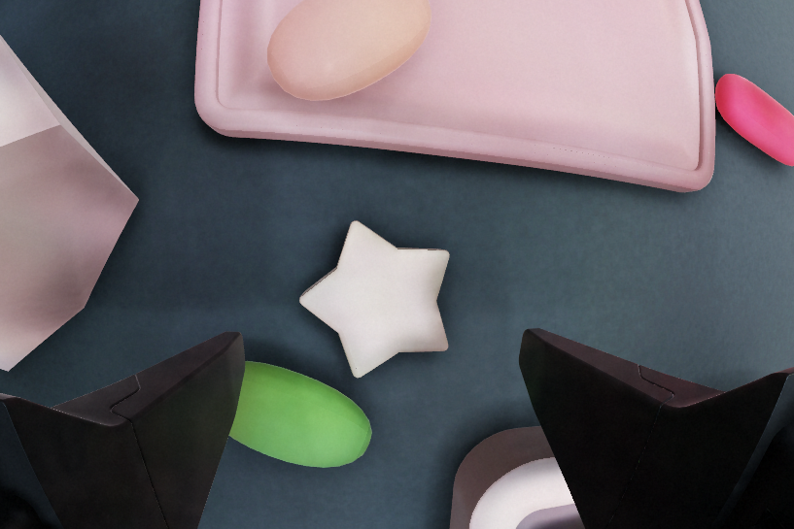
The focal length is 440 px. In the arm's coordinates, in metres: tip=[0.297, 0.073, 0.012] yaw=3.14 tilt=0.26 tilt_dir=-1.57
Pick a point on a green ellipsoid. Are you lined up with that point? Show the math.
Green ellipsoid: pixel (271, 421)
Where the gripper would land: (376, 324)
Gap right in the image: about -0.035 m
Gap up in the image: about -0.031 m
Image right, in the arm's axes = (cos(yaw), sin(yaw)) = (cos(3.14), sin(3.14)) = (-1.000, 0.002)
Image up, in the arm's axes = (-sin(yaw), cos(yaw)) = (-0.002, -1.000)
Move = gap right * image right + gap up * image up = -0.035 * (-1.000, 0.002) + (-0.031) * (-0.002, -1.000) = (0.035, 0.031) m
Target = tip + move = (0.297, 0.073) + (0.035, 0.031) = (0.332, 0.104) m
Distance to move = sqrt(0.035^2 + 0.031^2) = 0.047 m
Lined up (within 0.02 m)? 0.047 >= 0.02, so no
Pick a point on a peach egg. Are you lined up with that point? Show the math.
Peach egg: pixel (348, 57)
Where the gripper would land: (376, 324)
Gap right in the image: about -0.009 m
Gap up in the image: about 0.082 m
Image right, in the arm's axes = (cos(yaw), sin(yaw)) = (cos(3.14), sin(3.14)) = (-1.000, 0.002)
Image up, in the arm's axes = (-sin(yaw), cos(yaw)) = (-0.002, -1.000)
Move = gap right * image right + gap up * image up = -0.009 * (-1.000, 0.002) + 0.082 * (-0.002, -1.000) = (0.009, -0.082) m
Target = tip + move = (0.297, 0.073) + (0.009, -0.082) = (0.306, -0.009) m
Distance to move = sqrt(0.009^2 + (-0.082)^2) = 0.082 m
Lined up (within 0.02 m)? 0.082 >= 0.02, so no
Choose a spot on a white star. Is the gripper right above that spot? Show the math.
White star: pixel (391, 284)
Where the gripper would land: (376, 324)
Gap right in the image: about 0.005 m
Gap up in the image: about 0.013 m
Image right, in the arm's axes = (cos(yaw), sin(yaw)) = (cos(3.14), sin(3.14)) = (-1.000, 0.002)
Image up, in the arm's axes = (-sin(yaw), cos(yaw)) = (-0.002, -1.000)
Move = gap right * image right + gap up * image up = 0.005 * (-1.000, 0.002) + 0.013 * (-0.002, -1.000) = (-0.005, -0.013) m
Target = tip + move = (0.297, 0.073) + (-0.005, -0.013) = (0.292, 0.060) m
Distance to move = sqrt((-0.005)^2 + (-0.013)^2) = 0.014 m
Lined up (within 0.02 m)? 0.014 < 0.02, so yes
